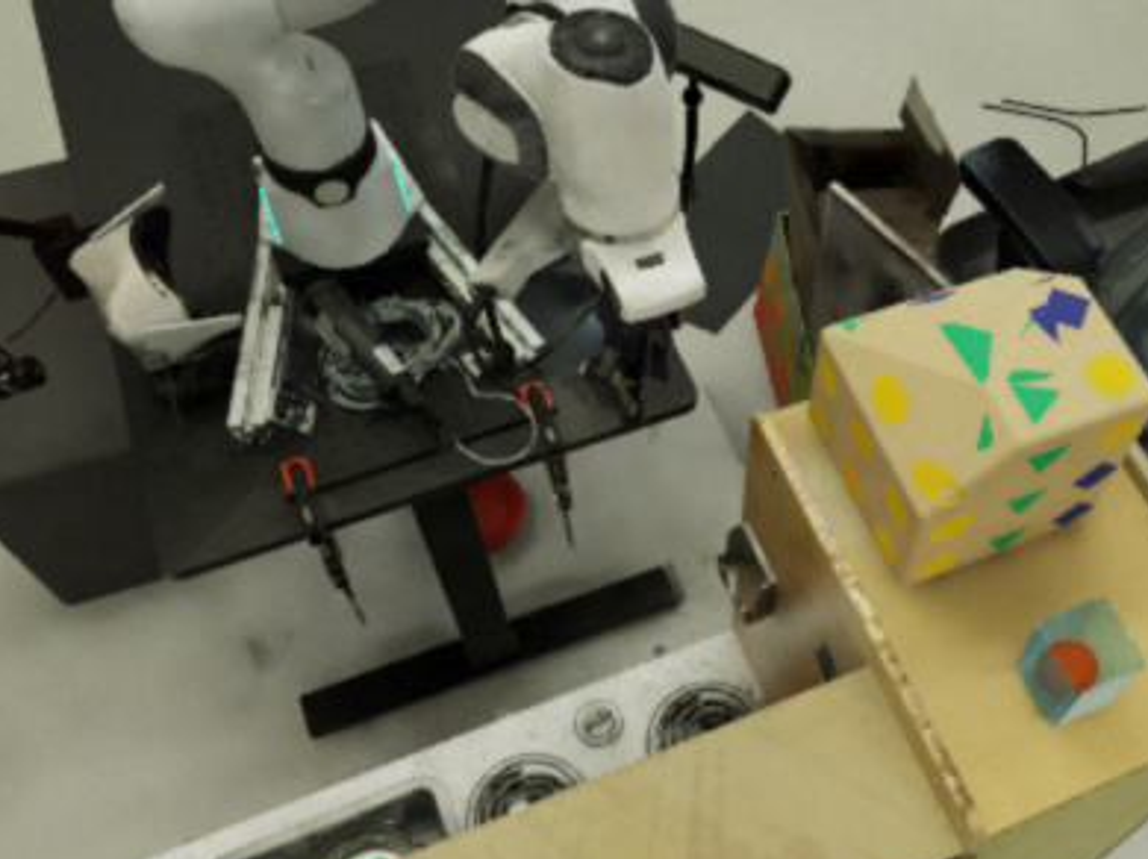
Set the gripper width for the translucent container at column 1061, row 707: how wide is it? Answer: 3.4 inches.
Edge to edge, how wide is the patterned cube block at column 1014, row 436? Answer: 9.6 inches.
Give the depth of the translucent container at column 1061, row 707 relative to the camera. Answer: 35.6 inches.
